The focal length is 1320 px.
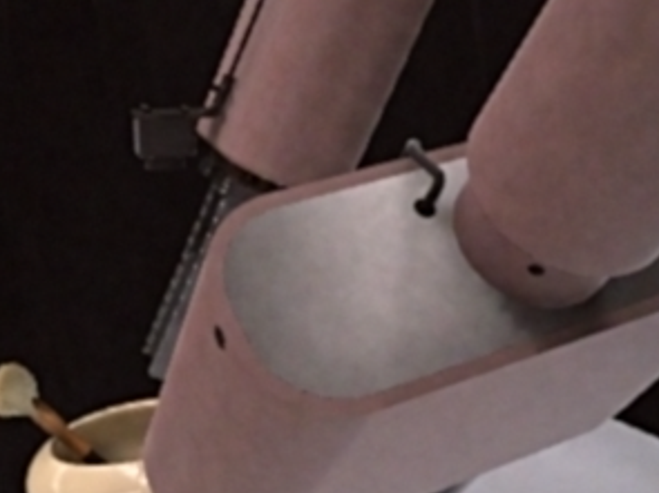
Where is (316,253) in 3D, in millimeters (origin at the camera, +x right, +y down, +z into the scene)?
(-3, 1, 272)

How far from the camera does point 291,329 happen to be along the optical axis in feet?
0.85

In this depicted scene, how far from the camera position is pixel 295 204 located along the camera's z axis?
27.8 cm

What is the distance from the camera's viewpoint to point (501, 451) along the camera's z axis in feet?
1.14

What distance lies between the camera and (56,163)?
1554 millimetres

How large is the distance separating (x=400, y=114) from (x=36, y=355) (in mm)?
618

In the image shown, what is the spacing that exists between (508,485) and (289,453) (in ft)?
1.51

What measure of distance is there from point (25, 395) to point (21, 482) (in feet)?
3.33

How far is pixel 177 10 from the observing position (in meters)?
1.66

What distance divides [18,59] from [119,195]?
0.20 m

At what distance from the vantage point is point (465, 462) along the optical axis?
1.109 feet

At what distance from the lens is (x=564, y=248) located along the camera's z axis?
255mm

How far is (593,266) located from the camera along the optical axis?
259mm

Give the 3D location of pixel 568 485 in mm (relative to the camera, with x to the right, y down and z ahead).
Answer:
(126, 126, 697)

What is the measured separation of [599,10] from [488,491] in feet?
1.69

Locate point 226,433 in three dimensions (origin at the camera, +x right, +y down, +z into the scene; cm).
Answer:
(-2.2, 3.9, 27.5)

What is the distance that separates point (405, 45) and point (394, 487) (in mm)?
228

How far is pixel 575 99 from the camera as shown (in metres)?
0.23
